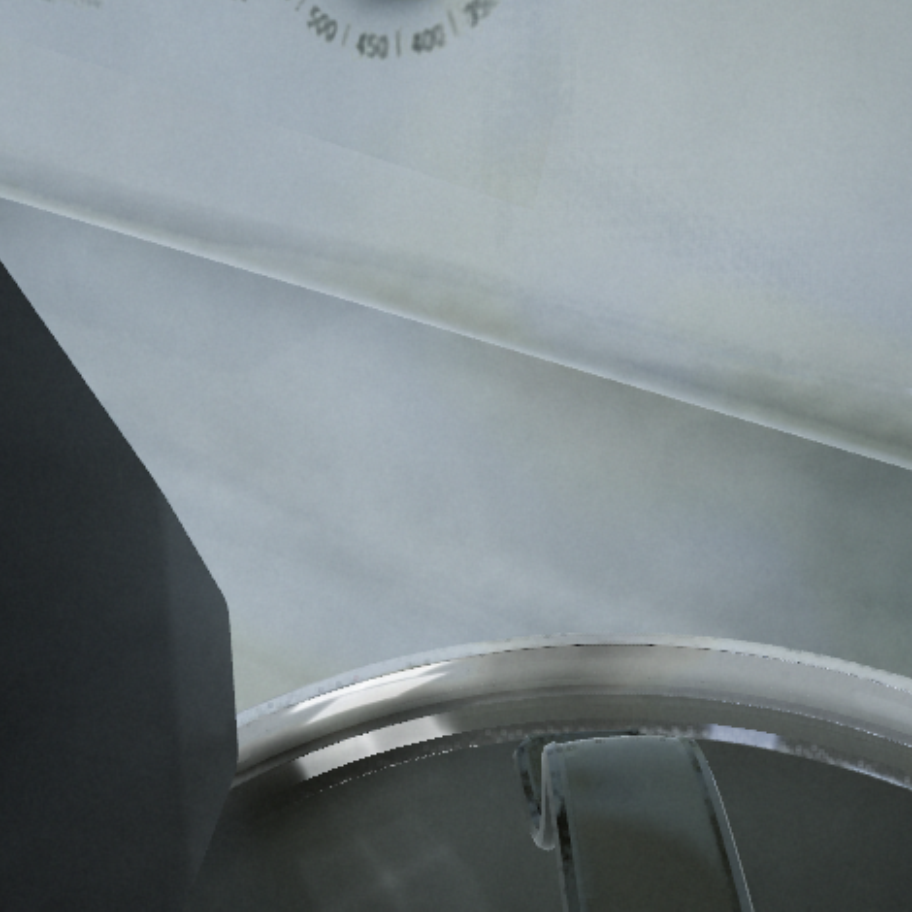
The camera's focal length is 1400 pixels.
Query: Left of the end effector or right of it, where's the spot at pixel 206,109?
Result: Left.
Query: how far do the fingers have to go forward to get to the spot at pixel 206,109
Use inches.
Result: 8.7 in.
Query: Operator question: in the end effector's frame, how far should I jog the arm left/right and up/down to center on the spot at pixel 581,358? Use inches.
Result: Right 0.2 in / down 0.8 in.
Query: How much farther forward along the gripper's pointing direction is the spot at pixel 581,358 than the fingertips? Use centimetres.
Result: 17.1 cm.
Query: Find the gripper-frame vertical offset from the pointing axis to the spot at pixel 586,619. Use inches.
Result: Down 4.1 in.
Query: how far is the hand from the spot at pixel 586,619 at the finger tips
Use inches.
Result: 10.4 in.
